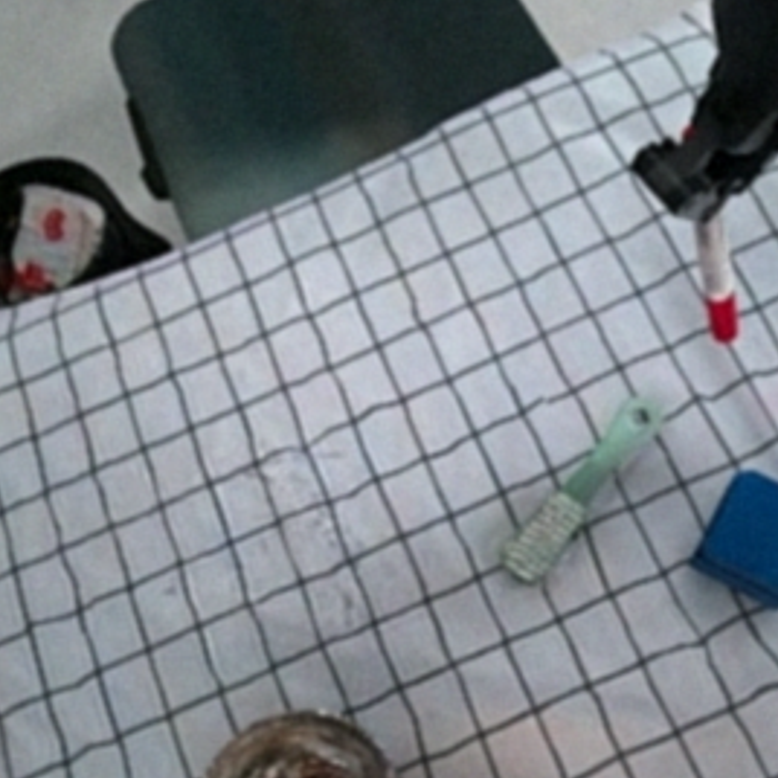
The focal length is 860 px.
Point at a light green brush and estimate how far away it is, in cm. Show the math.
Pixel: (619, 445)
Edge pixels: (514, 578), (658, 407)
Span in pixels = √((658 − 514)² + (578 − 407)²) = 224 px
Physical span ≈ 15.7 cm
Depth = focal length × physical span / span in pixels = 860 × 15.7 / 224 = 60.3 cm
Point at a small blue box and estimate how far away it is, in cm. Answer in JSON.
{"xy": [750, 558], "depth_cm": 51.7}
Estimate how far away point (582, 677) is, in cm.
56.2
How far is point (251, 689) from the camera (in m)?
0.587
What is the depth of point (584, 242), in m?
0.654
